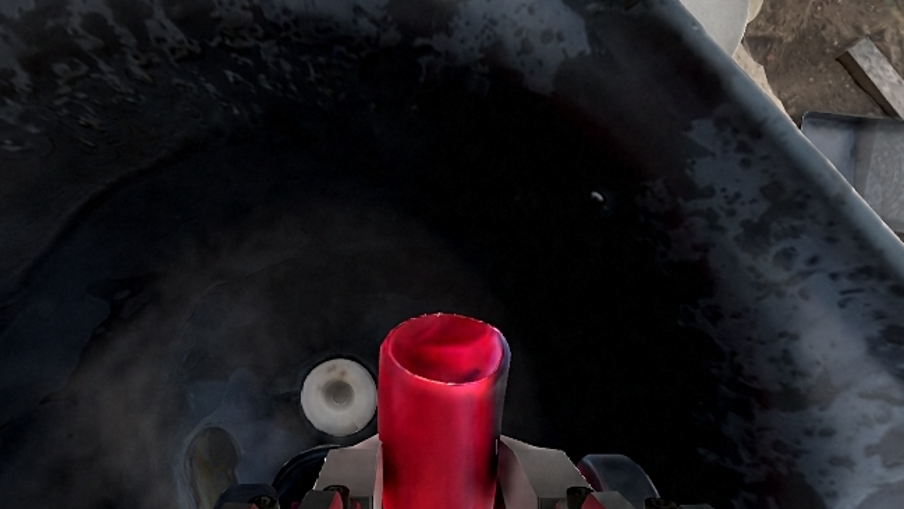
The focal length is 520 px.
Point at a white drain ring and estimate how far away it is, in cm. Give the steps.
Location: (326, 403)
Opposite edges: (312, 370), (366, 424)
Span in pixels = √((366 - 312)² + (424 - 370)²) = 76 px
Real span ≈ 5.9 cm
Depth = focal length · real span / span in pixels = 520 · 5.9 / 76 = 40.4 cm
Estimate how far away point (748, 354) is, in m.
0.223
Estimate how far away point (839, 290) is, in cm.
20.8
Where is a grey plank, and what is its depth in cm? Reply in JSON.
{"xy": [887, 94], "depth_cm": 125.7}
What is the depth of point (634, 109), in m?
0.215
